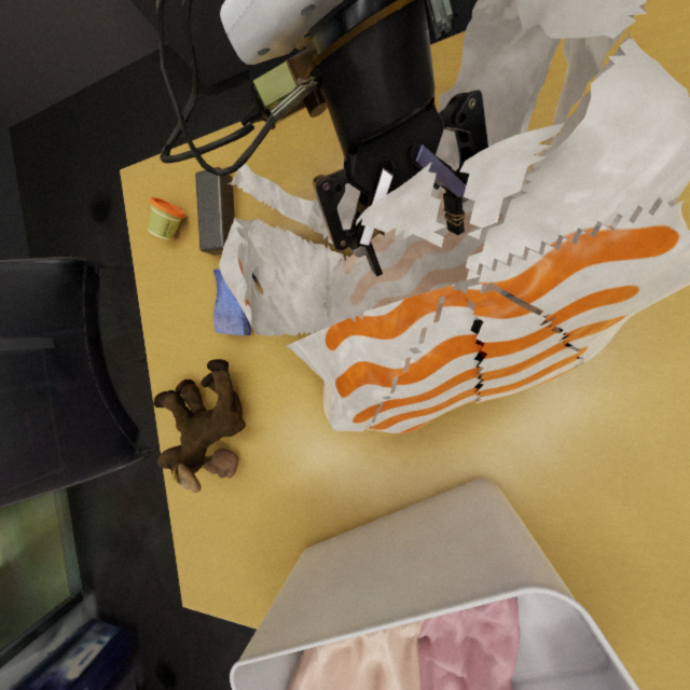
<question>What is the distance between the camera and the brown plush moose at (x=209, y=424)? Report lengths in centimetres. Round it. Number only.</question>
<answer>40</answer>
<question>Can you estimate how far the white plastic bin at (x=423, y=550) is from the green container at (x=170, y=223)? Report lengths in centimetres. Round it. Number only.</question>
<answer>61</answer>
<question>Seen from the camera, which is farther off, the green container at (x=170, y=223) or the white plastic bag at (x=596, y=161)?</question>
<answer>green container</answer>
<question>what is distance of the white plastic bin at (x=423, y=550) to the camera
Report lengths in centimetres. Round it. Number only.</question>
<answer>29</answer>
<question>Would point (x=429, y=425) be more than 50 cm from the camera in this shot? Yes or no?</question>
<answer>no</answer>
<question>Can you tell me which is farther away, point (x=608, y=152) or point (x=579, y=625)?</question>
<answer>point (x=579, y=625)</answer>
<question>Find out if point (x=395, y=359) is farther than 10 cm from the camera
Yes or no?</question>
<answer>yes</answer>
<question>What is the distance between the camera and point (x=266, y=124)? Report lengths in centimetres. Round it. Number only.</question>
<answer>18</answer>
